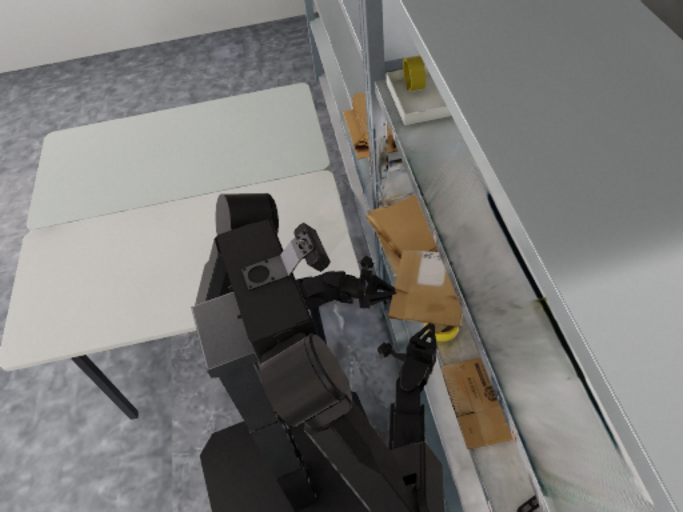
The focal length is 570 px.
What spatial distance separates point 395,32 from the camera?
179.4cm

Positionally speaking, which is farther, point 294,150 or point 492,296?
point 294,150

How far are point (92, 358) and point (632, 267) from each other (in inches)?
97.77

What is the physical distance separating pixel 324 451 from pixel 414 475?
0.232m

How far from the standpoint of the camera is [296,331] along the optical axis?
3.182 ft

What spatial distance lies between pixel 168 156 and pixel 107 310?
75.4 centimetres

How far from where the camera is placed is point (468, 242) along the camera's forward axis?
1249mm

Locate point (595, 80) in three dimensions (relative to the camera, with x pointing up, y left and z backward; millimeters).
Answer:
(285, -413, -922)

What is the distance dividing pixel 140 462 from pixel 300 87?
1739 mm

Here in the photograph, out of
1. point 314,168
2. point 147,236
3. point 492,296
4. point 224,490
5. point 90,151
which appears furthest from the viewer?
point 90,151

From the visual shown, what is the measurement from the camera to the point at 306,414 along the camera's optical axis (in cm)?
92.4

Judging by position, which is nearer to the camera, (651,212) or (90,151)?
(651,212)

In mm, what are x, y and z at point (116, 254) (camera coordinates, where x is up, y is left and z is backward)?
(7, 812, -2050)

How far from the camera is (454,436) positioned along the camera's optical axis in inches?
70.50

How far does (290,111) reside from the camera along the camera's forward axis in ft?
8.105

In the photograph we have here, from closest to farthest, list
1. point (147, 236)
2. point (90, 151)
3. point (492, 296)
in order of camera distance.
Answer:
point (492, 296), point (147, 236), point (90, 151)

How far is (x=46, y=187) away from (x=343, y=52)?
53.68 inches

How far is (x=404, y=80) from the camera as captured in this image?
63.29 inches

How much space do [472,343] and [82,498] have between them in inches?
66.60

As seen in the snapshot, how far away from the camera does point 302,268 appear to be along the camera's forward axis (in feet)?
6.329

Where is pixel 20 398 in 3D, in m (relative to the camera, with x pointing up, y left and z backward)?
(-0.632, 1.427, -2.522)

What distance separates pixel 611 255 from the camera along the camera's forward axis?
0.707m
